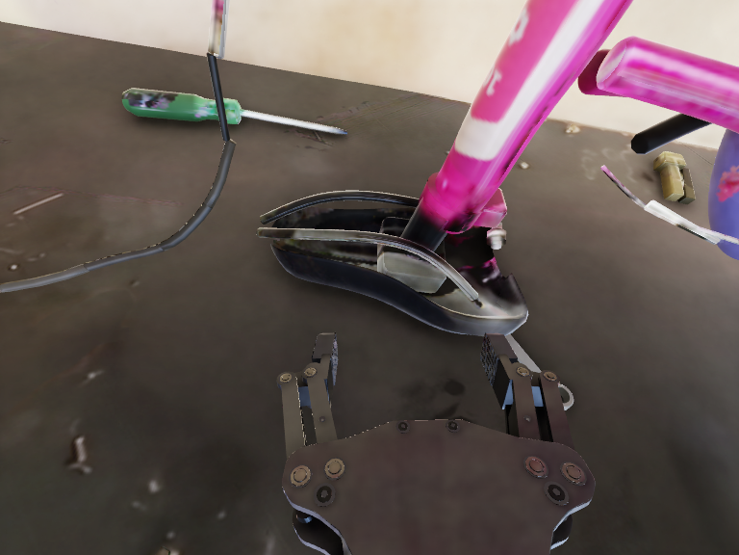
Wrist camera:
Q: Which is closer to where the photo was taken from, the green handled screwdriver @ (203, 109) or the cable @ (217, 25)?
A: The cable, I think.
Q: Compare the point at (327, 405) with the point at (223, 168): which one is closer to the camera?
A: The point at (327, 405) sits closer.
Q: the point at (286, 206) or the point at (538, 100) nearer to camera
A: The point at (538, 100) is in front.
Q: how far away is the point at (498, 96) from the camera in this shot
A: I'd say 12.6 centimetres.
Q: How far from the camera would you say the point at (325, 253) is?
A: Estimated at 23.1 centimetres.
